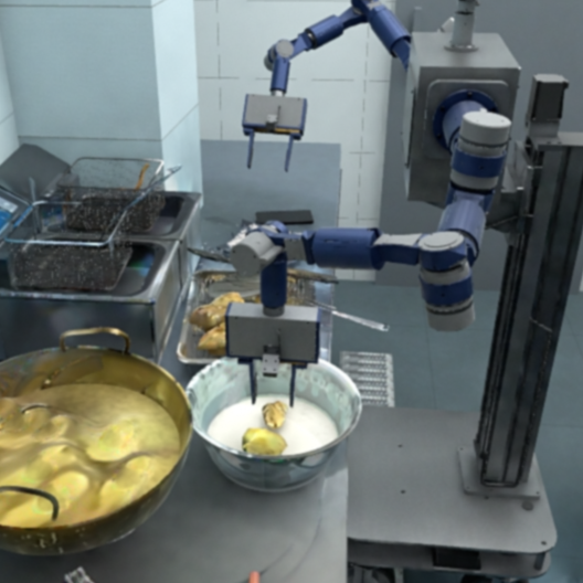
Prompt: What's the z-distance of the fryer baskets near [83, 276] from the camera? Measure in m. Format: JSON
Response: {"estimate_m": 1.59}

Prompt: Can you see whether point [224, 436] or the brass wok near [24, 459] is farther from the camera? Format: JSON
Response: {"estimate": "point [224, 436]"}

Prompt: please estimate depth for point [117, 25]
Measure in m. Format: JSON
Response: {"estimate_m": 1.78}

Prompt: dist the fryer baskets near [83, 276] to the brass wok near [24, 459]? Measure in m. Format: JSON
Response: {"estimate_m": 0.53}

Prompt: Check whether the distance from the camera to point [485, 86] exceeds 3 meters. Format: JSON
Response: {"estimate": false}

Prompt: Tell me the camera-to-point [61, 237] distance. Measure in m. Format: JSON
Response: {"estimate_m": 1.74}

